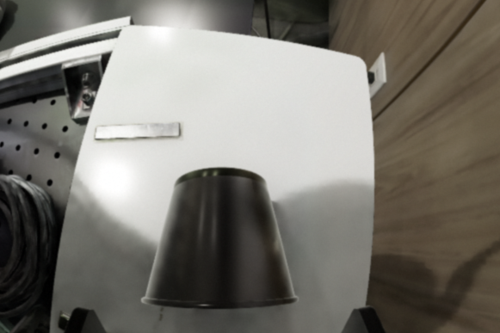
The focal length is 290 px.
Query: Does the dark cup located at (192, 265) sit on the left-hand side of the gripper in this picture?
1. No
2. Yes
Result: 2
Query: which way to nudge the arm for the grey cable coil located at (23, 219), left or right
1. left
2. right
Result: 1
Query: Robot self-check: advance 30 cm in gripper direction; still short of the surface at (422, 261)?
1. No
2. Yes
Result: 1
Query: Is the dark cup located at (192, 265) higher or lower than the gripper's aim point in the wrist camera, and by what distance?
Result: up: 0.8 cm
Query: Along the direction of approach, how far does the dark cup located at (192, 265) lie ahead of the tips?
Result: 1.1 cm
